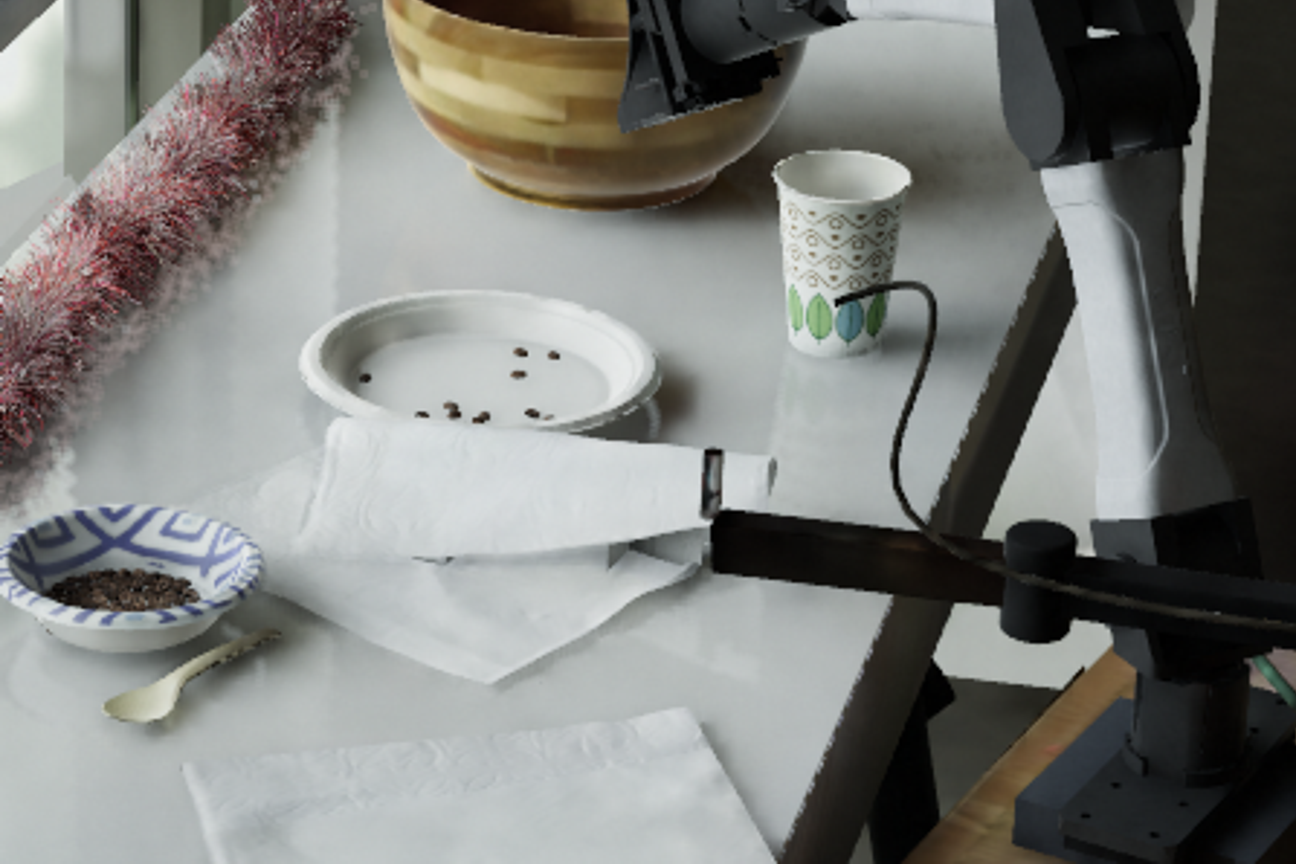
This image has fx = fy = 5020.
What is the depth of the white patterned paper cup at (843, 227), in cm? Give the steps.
True size: about 13.6 cm
Edges: (843, 150), (843, 358)
Size in pixels = 358 - 150 = 208 px
Depth = focal length * true size / size in pixels = 5020 * 13.6 / 208 = 328.2 cm
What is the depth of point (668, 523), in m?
2.874
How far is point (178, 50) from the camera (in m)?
4.057
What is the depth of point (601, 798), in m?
2.643
